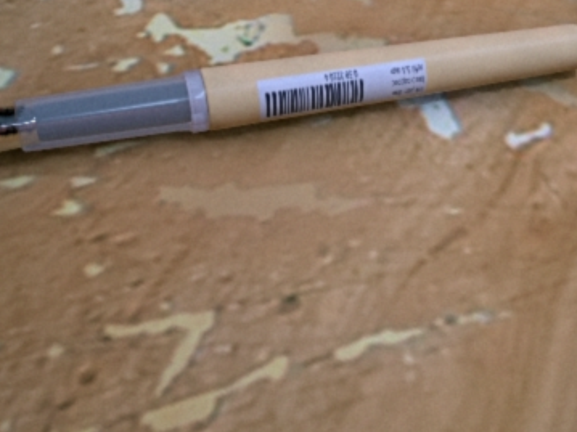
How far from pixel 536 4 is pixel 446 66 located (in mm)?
43

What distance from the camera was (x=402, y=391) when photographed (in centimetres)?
15.0

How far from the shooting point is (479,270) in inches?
6.52

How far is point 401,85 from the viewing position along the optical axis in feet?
0.617

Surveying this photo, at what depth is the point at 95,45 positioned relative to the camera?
0.207 m

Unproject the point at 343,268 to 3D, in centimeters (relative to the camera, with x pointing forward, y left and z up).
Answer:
(16.6, -0.9, -0.9)

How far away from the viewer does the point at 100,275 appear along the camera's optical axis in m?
0.166

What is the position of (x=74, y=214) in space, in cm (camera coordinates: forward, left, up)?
(17.5, 3.7, 0.0)

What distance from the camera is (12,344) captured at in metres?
0.157

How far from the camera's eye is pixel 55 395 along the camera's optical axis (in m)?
0.150

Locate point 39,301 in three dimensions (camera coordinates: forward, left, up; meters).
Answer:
(0.162, 0.039, -0.013)

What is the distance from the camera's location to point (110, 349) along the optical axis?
0.156m

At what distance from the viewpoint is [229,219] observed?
0.174 metres
